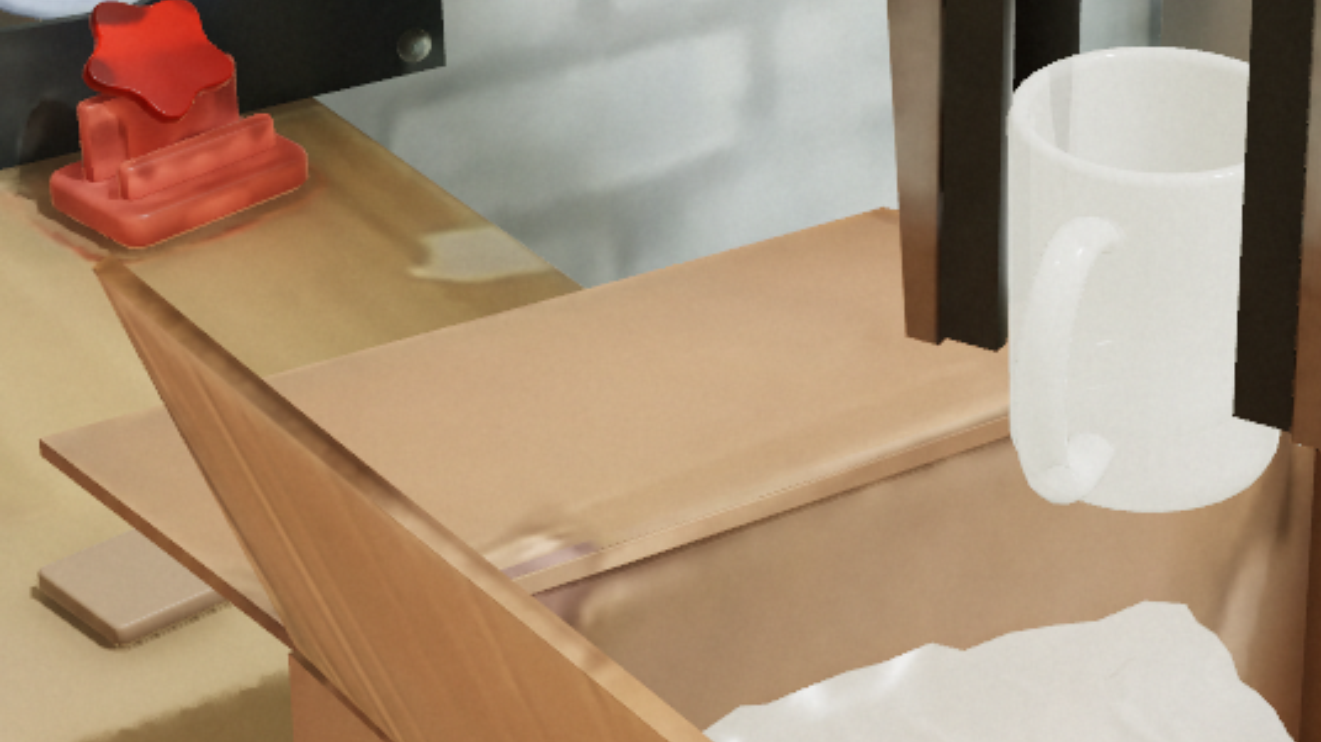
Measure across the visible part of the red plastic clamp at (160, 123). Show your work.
Real span: about 4.8 cm
Edges: (54, 205), (233, 68)
Span in the image = sqrt((233 - 54)^2 + (205 - 68)^2) = 225 px
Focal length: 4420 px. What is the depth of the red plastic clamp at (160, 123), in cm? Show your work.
Depth = focal length * real span / span in the image = 4420 * 4.8 / 225 = 94.3 cm
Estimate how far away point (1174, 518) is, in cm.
71.7
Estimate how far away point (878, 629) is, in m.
0.686
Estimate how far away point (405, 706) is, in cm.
57.0
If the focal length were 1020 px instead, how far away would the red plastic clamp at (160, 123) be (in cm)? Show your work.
Depth = focal length * real span / span in the image = 1020 * 4.8 / 225 = 21.8 cm
